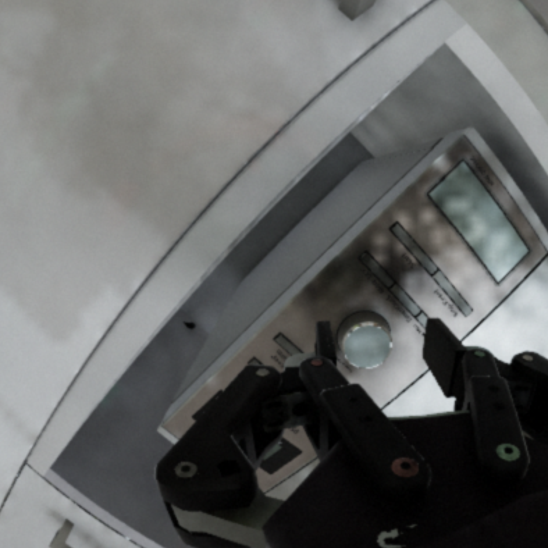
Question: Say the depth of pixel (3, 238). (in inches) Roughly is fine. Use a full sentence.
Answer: Pixel (3, 238) has a depth from the camera of 7 inches.

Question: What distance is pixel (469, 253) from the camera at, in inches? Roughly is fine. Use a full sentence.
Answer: Pixel (469, 253) has a depth from the camera of 7 inches.

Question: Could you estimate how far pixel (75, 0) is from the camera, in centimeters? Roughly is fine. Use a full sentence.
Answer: Relative to the camera, pixel (75, 0) sits at a depth of 14 centimeters.

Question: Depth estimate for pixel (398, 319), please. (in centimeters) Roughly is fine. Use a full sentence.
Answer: Pixel (398, 319) sits 19 centimeters from the camera.

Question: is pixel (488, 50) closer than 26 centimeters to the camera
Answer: Yes.

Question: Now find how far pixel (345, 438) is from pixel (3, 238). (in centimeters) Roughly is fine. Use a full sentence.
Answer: Pixel (3, 238) and pixel (345, 438) sit about 21 centimeters from each other.

